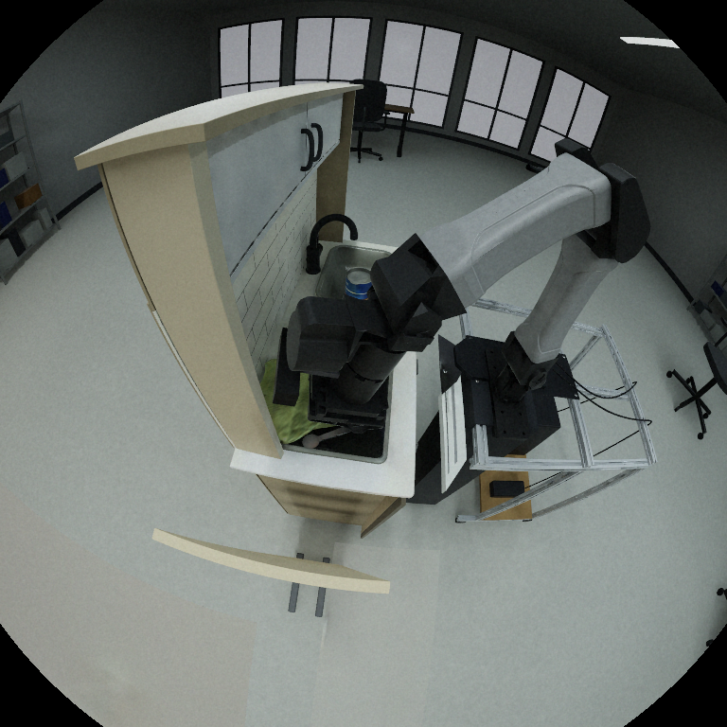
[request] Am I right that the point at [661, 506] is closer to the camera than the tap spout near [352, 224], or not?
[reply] No
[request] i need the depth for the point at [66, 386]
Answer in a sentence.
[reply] In camera coordinates, the point at [66, 386] has a depth of 1.122m.
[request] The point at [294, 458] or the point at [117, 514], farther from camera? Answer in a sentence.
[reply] Of the point at [294, 458] and the point at [117, 514], the more remote from the camera is the point at [117, 514].
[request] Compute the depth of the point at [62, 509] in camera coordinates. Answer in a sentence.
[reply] Measured from the camera, the point at [62, 509] is 0.773m away.
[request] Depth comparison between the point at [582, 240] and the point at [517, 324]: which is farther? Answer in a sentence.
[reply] Of the two, the point at [582, 240] and the point at [517, 324], the farther is the point at [517, 324].
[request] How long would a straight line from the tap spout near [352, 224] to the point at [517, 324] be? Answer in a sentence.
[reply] The tap spout near [352, 224] and the point at [517, 324] are 1.453m apart.
